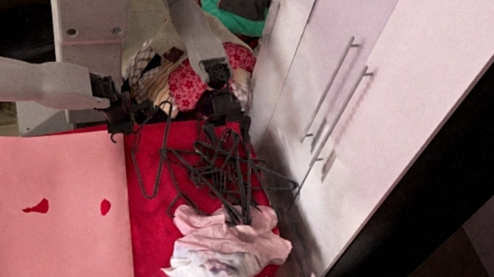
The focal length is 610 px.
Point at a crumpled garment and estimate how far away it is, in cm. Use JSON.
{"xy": [219, 267], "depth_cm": 164.3}
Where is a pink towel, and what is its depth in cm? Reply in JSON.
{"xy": [41, 169], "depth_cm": 173.0}
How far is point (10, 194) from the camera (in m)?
1.66
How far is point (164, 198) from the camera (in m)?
1.79
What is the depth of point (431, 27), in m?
1.22
